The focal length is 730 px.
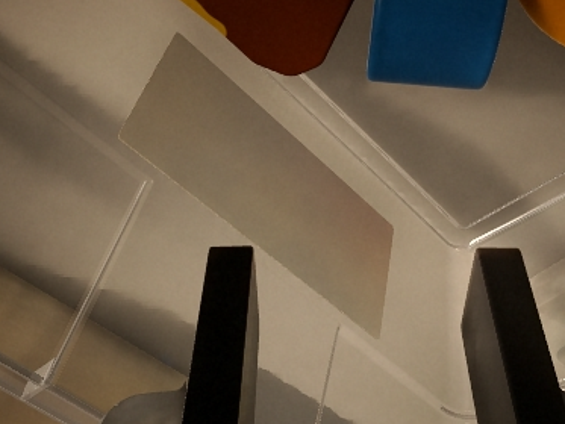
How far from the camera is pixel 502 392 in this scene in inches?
3.91

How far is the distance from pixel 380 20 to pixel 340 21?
0.046 feet

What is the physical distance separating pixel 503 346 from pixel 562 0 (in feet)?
0.340

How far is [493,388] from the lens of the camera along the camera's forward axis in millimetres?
105

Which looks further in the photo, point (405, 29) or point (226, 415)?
point (405, 29)

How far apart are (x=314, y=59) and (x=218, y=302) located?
0.331 feet

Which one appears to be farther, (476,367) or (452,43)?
(452,43)

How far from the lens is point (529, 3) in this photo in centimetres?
17.4

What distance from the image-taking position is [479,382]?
114mm

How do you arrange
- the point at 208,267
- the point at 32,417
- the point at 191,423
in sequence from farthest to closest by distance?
1. the point at 32,417
2. the point at 208,267
3. the point at 191,423

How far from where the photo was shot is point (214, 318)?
106 millimetres

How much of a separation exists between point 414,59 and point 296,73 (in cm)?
3.4

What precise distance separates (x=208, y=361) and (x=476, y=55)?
0.110 meters

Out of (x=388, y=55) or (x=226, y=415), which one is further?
(x=388, y=55)

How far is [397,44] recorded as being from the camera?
0.175 metres

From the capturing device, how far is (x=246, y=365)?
10.4cm

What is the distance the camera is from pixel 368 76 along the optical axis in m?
0.186

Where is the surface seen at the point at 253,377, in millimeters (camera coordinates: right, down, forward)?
(-5, 27, 117)

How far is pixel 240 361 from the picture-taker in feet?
0.327

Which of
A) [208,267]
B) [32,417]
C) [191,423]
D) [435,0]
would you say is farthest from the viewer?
[32,417]

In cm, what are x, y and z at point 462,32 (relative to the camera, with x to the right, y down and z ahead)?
(4.3, -4.3, 17.0)

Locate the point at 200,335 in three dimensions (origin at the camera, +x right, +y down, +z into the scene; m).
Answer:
(-0.012, 0.017, 0.103)
